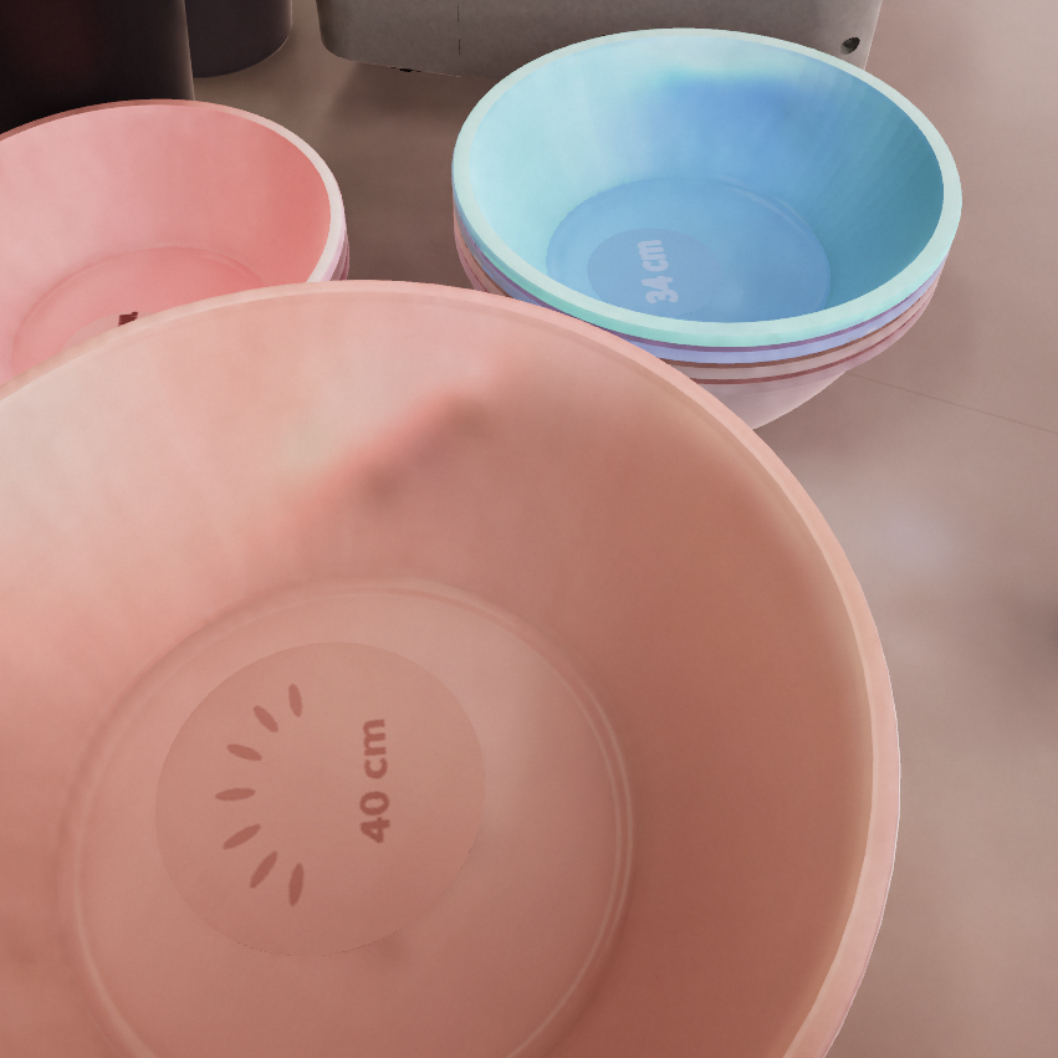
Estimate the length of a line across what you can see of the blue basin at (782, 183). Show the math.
Physical size ≈ 33.7 cm
Opposite edges: (452, 187), (961, 187)
Apparent size = 961 - 452 = 509 px
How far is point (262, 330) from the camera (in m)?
0.538
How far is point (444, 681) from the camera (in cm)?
55.2
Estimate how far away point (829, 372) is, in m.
0.741
